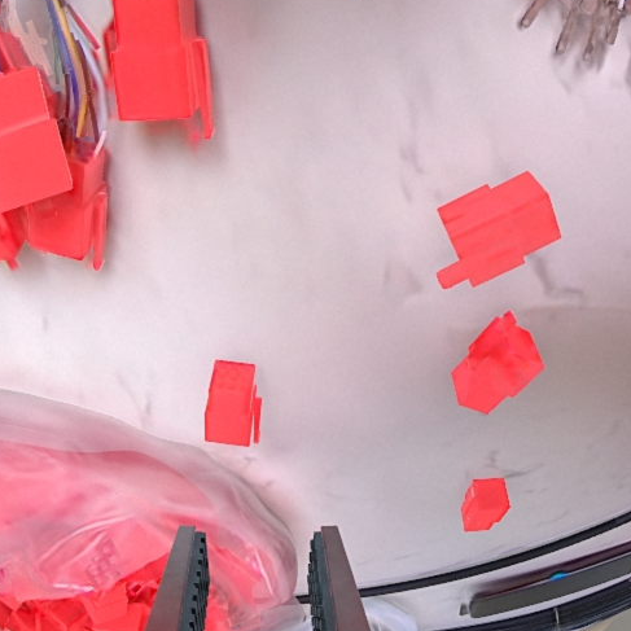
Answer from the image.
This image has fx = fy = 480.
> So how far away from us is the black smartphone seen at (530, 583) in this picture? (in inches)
12.7
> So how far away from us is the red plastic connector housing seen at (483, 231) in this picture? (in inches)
4.5
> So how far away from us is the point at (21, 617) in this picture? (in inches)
7.2
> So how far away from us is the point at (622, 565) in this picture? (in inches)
12.6
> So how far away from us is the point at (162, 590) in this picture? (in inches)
4.0
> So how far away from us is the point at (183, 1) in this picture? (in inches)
3.3
